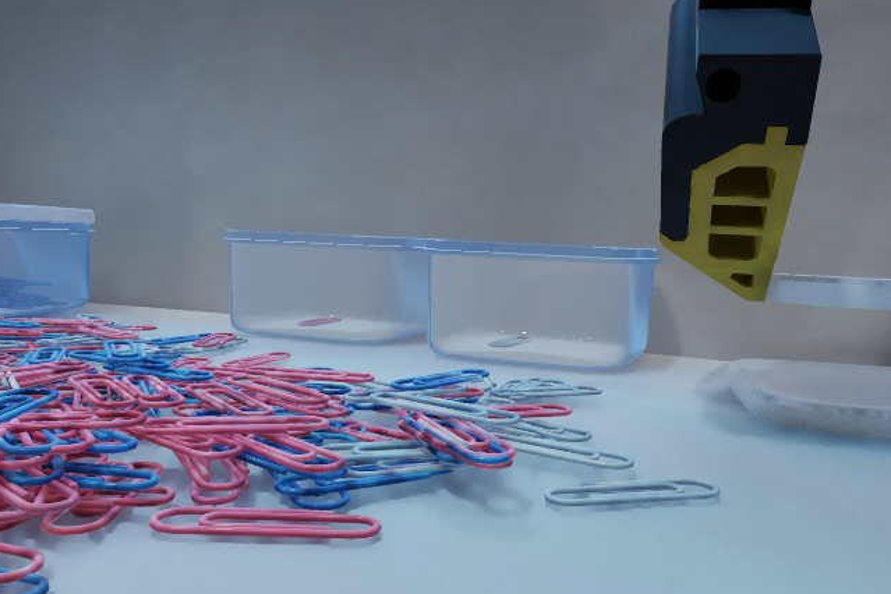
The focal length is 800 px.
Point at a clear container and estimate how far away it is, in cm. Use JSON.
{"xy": [569, 289], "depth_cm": 25.0}
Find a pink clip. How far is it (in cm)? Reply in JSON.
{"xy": [227, 529], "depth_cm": 10.5}
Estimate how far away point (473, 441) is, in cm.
12.6
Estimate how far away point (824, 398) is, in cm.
19.7
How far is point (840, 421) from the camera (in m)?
0.182
